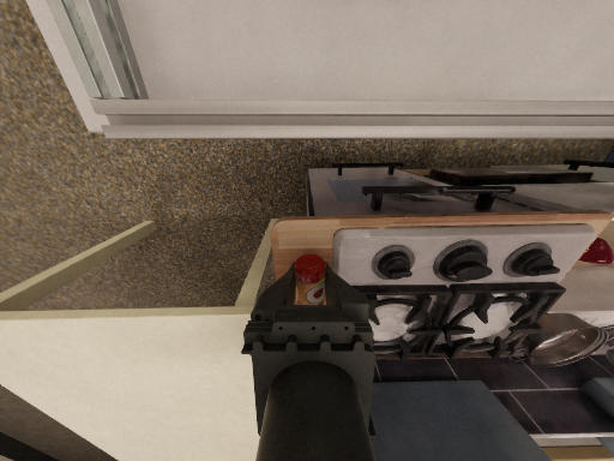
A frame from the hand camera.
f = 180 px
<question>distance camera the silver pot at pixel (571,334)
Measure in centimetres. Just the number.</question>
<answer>28.2</answer>
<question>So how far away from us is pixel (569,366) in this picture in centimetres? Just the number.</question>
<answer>30.4</answer>
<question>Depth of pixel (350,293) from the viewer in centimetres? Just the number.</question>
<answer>13.7</answer>
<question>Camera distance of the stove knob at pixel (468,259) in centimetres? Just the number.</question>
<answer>19.4</answer>
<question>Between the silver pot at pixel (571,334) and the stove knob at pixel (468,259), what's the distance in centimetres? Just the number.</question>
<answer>29.2</answer>
